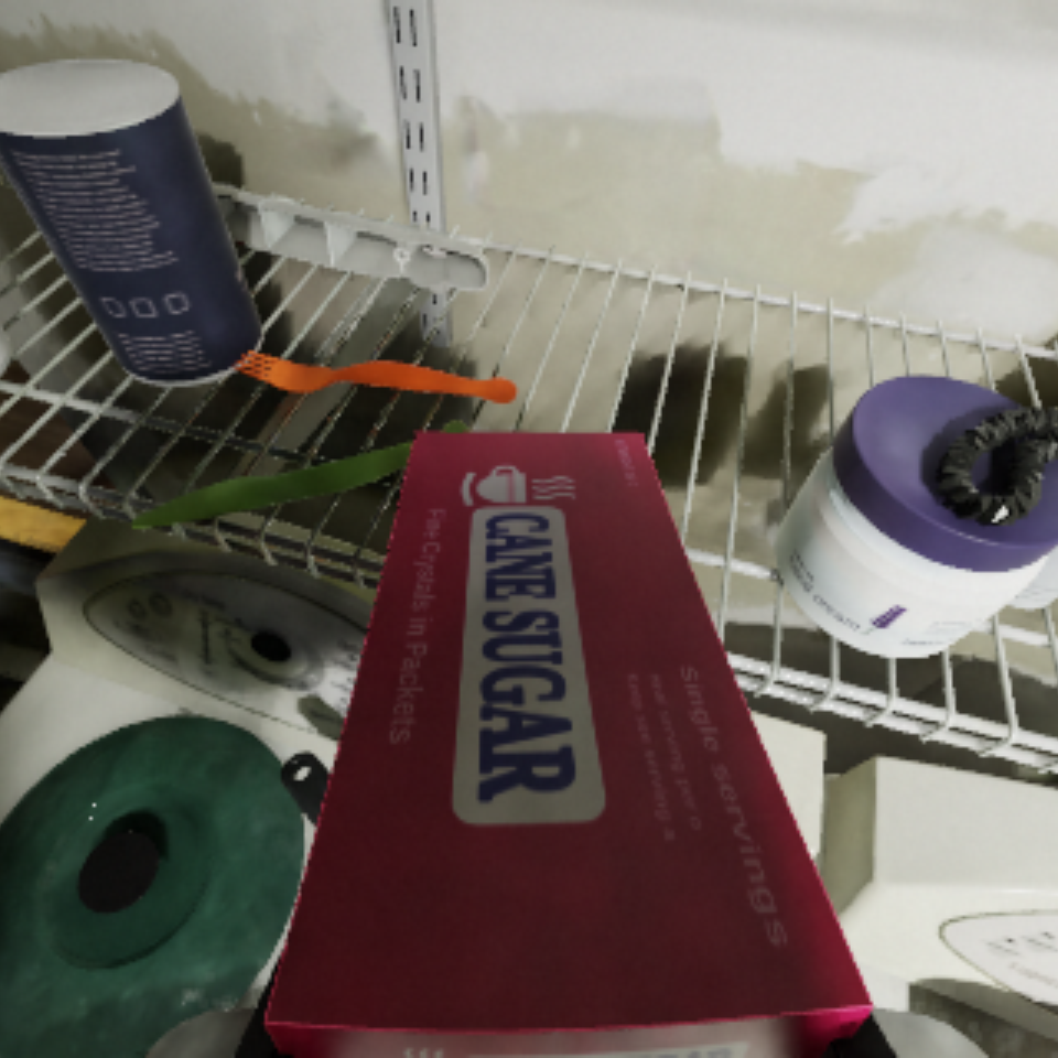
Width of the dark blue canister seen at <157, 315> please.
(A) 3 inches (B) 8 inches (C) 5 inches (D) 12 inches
(A) 3 inches

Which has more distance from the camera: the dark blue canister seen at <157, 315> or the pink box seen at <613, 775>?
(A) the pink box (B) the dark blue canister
(B) the dark blue canister

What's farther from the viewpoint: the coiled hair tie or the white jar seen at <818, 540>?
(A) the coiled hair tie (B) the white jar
(B) the white jar

